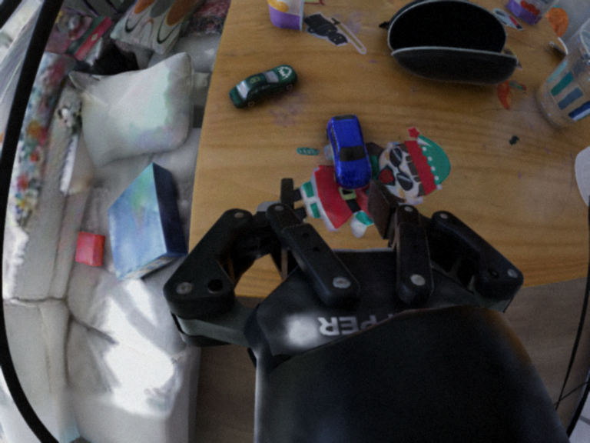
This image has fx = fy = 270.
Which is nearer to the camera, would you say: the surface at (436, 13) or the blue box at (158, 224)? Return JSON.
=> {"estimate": "surface at (436, 13)"}
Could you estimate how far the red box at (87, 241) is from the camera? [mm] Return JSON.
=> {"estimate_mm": 818}
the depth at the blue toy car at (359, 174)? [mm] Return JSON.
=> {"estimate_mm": 219}
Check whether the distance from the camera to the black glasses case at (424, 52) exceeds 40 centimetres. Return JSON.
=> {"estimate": false}
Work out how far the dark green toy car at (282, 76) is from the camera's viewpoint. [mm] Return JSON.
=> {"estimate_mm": 243}
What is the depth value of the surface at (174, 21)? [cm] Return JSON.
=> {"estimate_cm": 82.7}
